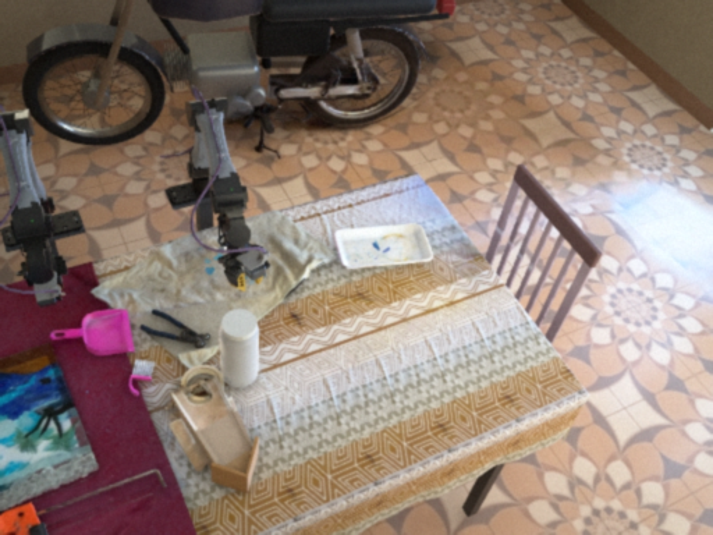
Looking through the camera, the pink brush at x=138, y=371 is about 184 cm away.
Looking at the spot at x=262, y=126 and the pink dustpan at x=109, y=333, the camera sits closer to the pink dustpan at x=109, y=333.
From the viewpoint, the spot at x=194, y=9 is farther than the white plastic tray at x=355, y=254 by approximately 74 cm.
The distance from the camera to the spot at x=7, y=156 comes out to 171 cm.
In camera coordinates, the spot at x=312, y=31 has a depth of 317 cm.
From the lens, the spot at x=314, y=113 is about 367 cm away.
